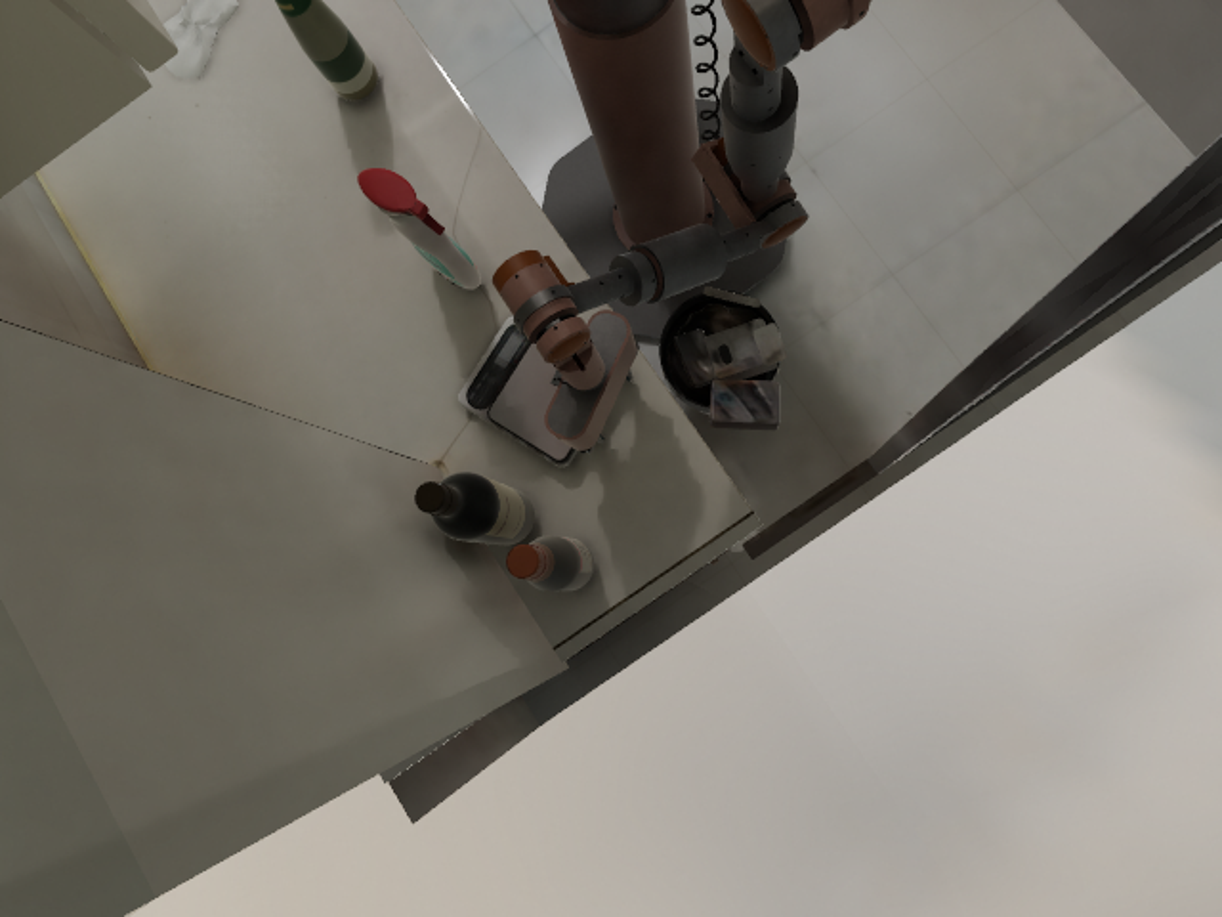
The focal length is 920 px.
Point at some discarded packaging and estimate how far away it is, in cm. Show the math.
Pixel: (736, 396)
Edge pixels: (710, 405), (780, 405)
Apparent size = 780 - 710 = 70 px
Actual size ≈ 12.3 cm
Depth = focal length · actual size / apparent size = 920 · 12.3 / 70 = 161.7 cm
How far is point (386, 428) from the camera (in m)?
1.19
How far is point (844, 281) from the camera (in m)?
1.90
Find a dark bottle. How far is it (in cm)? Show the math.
Pixel: (480, 520)
Edge pixels: (478, 542), (491, 479)
Apparent size = √((491 - 478)² + (542 - 479)²) = 64 px
Actual size ≈ 6.7 cm
Depth = focal length · actual size / apparent size = 920 · 6.7 / 64 = 96.3 cm
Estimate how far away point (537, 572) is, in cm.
89.3
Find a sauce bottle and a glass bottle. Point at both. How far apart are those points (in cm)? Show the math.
Sauce bottle: pixel (547, 574), depth ≈ 93.2 cm
Glass bottle: pixel (358, 85), depth ≈ 121.7 cm
Difference across the image ≈ 66.7 cm
Depth difference = 121.7 - 93.2 = 28.5 cm
Straight-line distance = √(difference across the image² + depth difference²) = √(66.7² + 28.5²) = 72.5 cm
